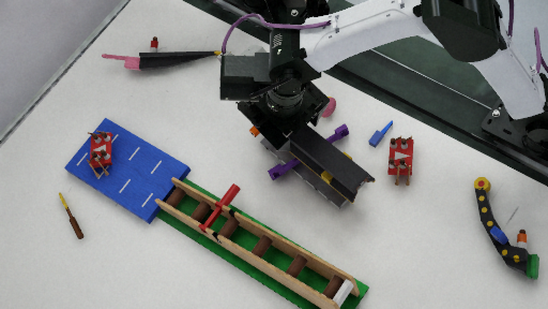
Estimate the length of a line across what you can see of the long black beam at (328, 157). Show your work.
Physical size ~ 4.1 cm
Opposite edges: (321, 167), (336, 148)
Size in pixels = sqrt((336 - 321)**2 + (167 - 148)**2) = 24 px
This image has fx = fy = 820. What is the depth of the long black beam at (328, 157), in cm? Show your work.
Distance = focal length * physical size / size in pixels = 820 * 4.1 / 24 = 140.1 cm
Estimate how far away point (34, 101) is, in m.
1.691
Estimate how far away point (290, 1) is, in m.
1.391
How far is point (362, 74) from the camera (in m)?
1.509
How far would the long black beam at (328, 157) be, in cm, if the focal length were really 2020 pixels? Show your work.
Distance = focal length * physical size / size in pixels = 2020 * 4.1 / 24 = 345.1 cm
